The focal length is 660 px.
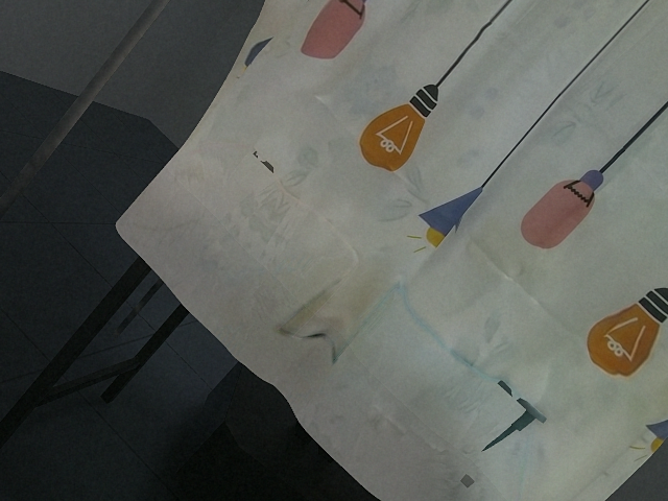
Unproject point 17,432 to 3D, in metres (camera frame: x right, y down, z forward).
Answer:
(-0.743, 0.427, 1.551)

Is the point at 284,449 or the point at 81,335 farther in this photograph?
the point at 284,449

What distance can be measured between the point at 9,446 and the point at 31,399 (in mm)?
199

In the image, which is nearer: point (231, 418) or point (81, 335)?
point (81, 335)

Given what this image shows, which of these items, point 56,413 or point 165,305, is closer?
point 56,413

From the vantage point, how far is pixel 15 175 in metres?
2.620

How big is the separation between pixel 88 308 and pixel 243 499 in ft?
2.918

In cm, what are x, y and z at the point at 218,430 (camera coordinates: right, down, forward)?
(-30.6, 47.7, 175.2)

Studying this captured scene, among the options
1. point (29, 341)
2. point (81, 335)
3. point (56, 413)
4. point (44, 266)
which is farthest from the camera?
point (44, 266)

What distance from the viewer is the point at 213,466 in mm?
1727

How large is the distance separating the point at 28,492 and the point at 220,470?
465 mm

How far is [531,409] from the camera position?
110.8cm

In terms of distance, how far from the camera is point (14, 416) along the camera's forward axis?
1.403m

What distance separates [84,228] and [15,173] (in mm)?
336

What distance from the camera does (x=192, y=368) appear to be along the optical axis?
7.893 feet

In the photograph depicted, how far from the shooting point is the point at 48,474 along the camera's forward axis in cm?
151.8

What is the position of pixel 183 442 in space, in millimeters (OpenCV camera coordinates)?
(-456, 580, 2001)

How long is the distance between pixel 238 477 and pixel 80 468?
1.276 ft

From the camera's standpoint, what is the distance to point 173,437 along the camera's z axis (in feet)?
6.506

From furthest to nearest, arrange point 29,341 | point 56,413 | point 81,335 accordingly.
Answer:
point 29,341 > point 56,413 > point 81,335

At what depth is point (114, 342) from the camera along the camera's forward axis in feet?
7.106

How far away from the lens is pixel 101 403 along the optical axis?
1.866 meters

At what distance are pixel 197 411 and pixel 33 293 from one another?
642 mm
